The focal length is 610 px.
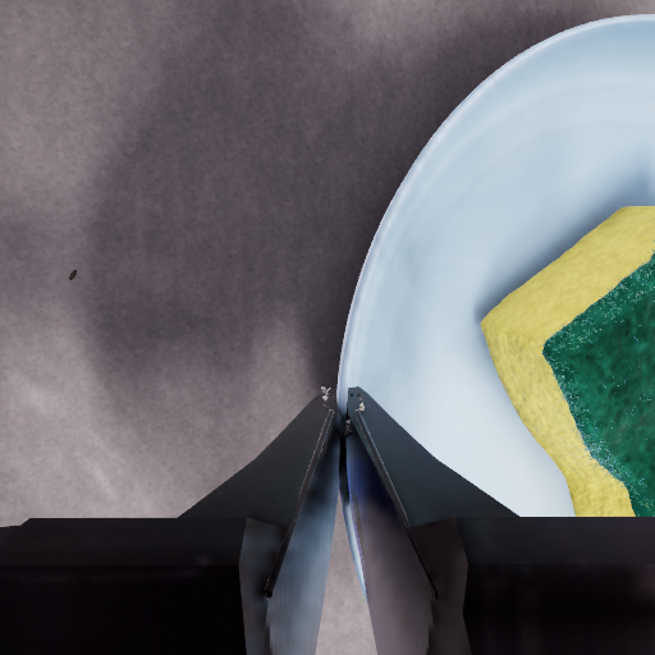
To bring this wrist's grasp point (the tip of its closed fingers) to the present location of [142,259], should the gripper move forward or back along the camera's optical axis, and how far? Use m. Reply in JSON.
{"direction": "forward", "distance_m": 0.021}

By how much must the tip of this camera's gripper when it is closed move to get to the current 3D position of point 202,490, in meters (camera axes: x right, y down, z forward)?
(-0.038, 0.026, 0.032)

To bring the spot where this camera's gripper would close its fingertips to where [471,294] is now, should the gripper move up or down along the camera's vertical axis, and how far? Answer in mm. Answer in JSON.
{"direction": "up", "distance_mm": 28}

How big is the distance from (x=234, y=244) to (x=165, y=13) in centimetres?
6.0

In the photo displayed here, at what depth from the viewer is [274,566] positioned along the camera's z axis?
0.235 feet

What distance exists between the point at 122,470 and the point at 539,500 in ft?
0.372

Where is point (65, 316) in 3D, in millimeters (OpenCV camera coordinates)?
(-65, -3, 151)

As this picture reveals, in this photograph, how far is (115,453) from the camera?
0.159 metres

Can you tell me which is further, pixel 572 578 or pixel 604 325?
pixel 604 325

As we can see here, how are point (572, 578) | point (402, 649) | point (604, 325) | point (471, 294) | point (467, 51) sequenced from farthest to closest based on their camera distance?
point (467, 51)
point (471, 294)
point (604, 325)
point (402, 649)
point (572, 578)

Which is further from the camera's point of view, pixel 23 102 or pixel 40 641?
pixel 23 102

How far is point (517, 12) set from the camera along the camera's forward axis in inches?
7.54

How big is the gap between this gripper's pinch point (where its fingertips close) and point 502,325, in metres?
0.045

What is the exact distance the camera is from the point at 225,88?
0.527ft

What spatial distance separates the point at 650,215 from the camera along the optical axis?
0.161 metres

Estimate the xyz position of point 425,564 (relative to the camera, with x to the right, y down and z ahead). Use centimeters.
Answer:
(1.1, 2.8, 7.1)

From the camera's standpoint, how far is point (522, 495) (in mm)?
166

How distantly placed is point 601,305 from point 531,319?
0.016 meters

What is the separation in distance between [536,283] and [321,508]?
0.285 feet

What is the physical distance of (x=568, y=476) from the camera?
0.170 metres

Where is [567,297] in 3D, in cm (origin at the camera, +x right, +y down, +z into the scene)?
(5.7, -0.7, 14.5)

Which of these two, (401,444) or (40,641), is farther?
(401,444)

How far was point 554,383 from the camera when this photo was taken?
0.140 m

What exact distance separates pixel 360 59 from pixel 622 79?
7.2cm

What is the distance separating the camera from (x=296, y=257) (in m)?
0.172

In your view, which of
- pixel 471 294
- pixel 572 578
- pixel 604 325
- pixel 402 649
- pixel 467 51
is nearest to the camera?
pixel 572 578

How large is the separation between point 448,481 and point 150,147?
11.4 cm
